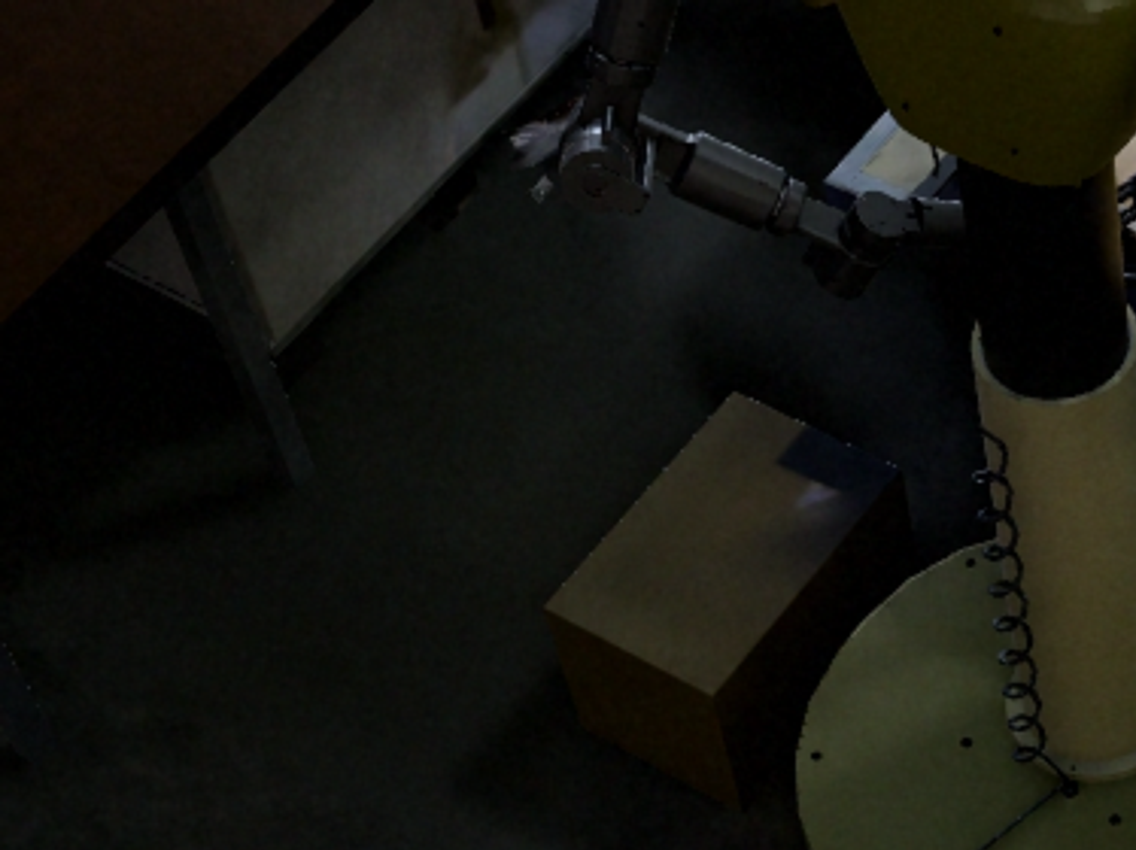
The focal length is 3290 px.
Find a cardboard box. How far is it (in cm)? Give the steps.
Pixel: (712, 669)
Edge pixels: (622, 746), (835, 440)
Apparent size = √((835 - 622)² + (746 - 440)²) = 373 px
Real size ≈ 44.9 cm
Depth = focal length · real size / apparent size = 3290 · 44.9 / 373 = 396.0 cm
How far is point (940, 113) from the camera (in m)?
2.729
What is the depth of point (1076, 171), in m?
2.705
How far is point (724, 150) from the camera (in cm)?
313.0
